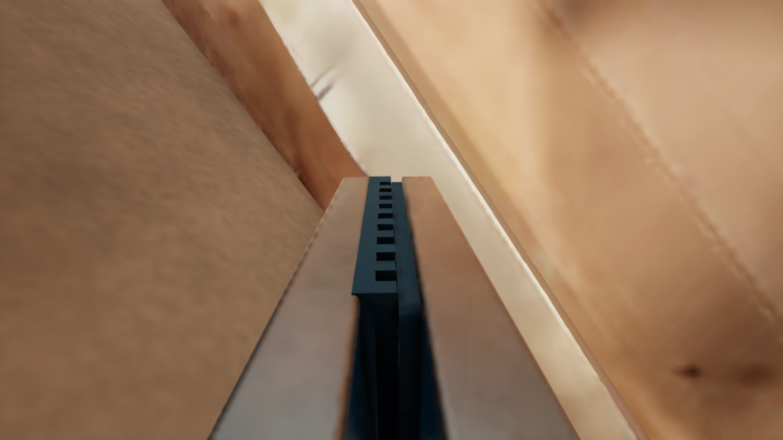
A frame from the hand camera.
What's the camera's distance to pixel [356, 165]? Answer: roughly 0.212 meters
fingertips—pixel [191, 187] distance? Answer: roughly 0.147 meters
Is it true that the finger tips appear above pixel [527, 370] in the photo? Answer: yes
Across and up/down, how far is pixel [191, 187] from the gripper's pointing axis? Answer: 0.096 meters left / 0.022 meters down
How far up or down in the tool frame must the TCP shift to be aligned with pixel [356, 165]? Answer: 0.019 meters down
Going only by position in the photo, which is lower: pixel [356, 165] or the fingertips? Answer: the fingertips
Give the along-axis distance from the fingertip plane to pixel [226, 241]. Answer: roughly 0.090 meters
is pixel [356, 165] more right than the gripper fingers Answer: no
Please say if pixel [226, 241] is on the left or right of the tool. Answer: left
